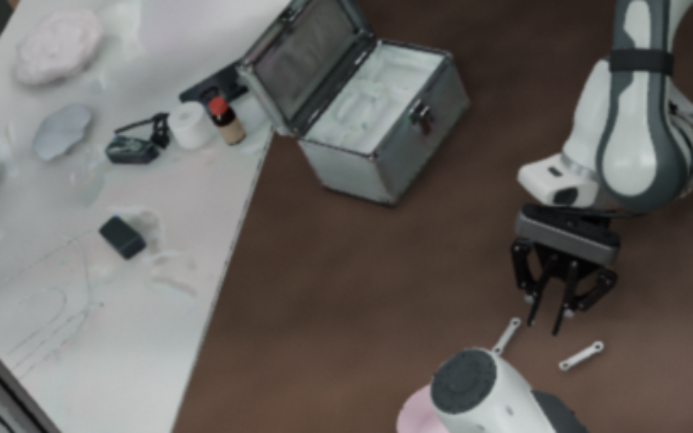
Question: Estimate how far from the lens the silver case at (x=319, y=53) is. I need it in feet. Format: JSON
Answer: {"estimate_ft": 7.5}

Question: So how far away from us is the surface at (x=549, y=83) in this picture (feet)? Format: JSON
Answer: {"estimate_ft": 7.5}

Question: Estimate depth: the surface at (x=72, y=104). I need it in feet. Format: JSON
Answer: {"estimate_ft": 8.8}

